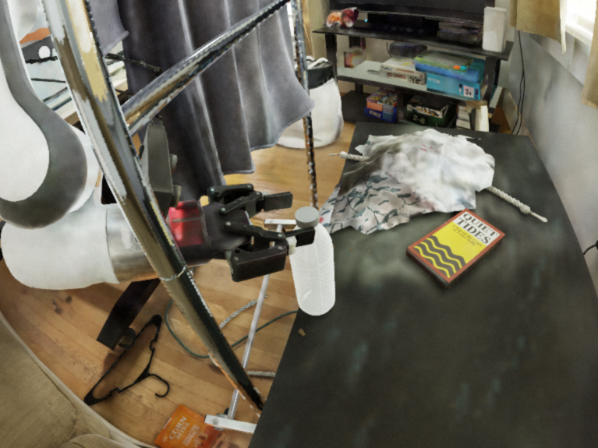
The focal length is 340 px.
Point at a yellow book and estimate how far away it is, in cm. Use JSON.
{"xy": [457, 248], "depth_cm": 55.8}
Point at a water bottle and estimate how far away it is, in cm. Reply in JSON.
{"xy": [314, 271], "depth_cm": 43.7}
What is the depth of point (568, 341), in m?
0.376
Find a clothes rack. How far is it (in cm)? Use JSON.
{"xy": [72, 35], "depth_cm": 13.4}
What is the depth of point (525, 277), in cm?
49.8
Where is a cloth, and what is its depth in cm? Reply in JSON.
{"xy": [454, 176], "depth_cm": 67.4}
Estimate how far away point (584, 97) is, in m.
0.478
